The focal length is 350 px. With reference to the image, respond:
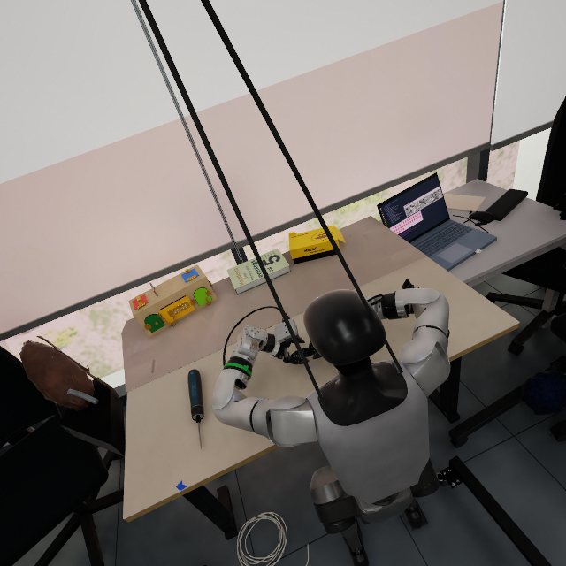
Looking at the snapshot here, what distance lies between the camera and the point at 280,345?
0.92 m

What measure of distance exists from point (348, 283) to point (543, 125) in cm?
161.1

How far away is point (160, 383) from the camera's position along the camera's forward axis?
117.8 centimetres

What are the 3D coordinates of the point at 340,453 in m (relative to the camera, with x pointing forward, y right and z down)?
(0.599, 0.098, 0.293)

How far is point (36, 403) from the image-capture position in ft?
4.98

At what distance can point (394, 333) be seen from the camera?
3.540 feet

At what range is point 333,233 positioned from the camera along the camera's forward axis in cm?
146.1

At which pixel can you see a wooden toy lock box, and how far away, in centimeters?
(160,309), 133.9 centimeters

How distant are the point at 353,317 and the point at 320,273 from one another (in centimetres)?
91.3

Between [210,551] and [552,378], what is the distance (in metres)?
1.53

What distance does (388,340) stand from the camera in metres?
1.07

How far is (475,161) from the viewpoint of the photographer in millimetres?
2021

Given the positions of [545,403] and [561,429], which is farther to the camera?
[561,429]

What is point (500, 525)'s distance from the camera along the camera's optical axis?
119.2 centimetres

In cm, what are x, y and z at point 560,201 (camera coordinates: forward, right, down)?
(150.8, 120.1, -35.5)

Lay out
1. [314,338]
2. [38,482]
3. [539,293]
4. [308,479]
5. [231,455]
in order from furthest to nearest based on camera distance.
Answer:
[539,293] → [308,479] → [38,482] → [231,455] → [314,338]

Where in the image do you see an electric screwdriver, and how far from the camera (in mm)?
(195,412), 1006 mm

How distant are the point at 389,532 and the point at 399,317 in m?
1.05

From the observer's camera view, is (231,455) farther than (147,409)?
No
